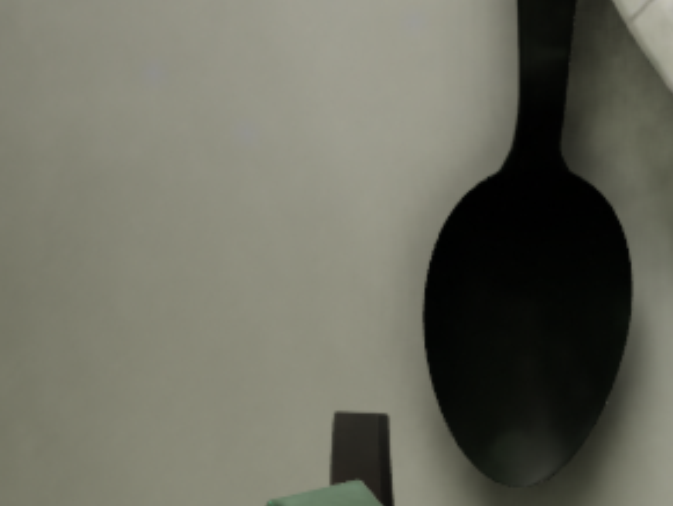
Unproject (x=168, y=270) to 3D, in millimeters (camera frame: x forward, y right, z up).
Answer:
(249, -32, -3)

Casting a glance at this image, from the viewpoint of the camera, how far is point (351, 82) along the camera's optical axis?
0.783 feet

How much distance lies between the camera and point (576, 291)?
0.804 ft

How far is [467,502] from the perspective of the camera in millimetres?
262

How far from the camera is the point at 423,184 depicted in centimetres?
24.4

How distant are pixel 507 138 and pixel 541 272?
0.03 m

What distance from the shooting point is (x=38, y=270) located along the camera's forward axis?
25.0 centimetres

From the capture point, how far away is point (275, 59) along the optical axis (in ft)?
0.78

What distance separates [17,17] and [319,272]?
7.4cm

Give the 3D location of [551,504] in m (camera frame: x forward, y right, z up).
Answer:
(0.261, 0.042, -0.050)

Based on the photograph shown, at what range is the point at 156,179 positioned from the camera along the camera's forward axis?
0.24 meters

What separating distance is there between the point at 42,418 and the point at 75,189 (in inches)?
1.89

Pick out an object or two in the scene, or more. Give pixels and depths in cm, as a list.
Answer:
- black spoon [555,295]: 24.7 cm

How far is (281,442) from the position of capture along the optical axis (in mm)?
259
